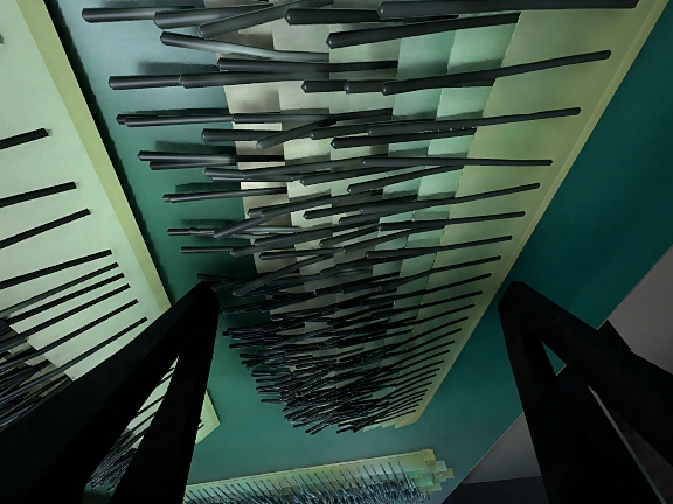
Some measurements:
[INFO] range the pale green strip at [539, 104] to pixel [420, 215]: 0.030 metres
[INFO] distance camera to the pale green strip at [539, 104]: 0.058 metres
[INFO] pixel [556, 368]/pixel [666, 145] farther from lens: Pixel [556, 368]
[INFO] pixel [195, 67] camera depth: 0.059 metres
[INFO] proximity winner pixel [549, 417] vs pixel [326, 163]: Pixel [326, 163]
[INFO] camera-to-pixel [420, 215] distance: 0.074 metres
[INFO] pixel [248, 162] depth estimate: 0.070 metres
